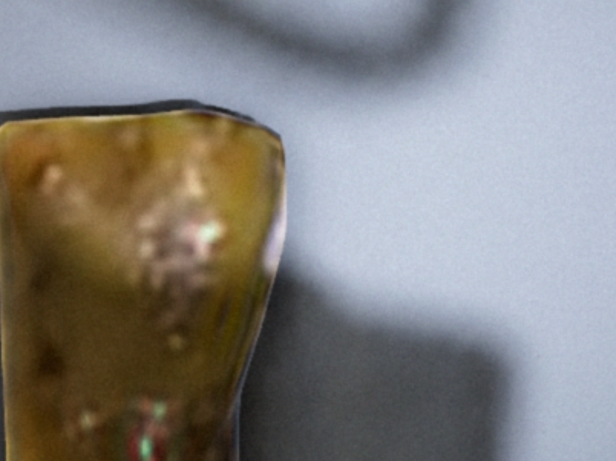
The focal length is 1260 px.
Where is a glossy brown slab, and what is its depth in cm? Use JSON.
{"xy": [195, 235], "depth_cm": 11.7}
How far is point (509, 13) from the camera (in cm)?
12.6
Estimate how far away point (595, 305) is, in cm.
13.1
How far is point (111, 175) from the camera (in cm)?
11.8
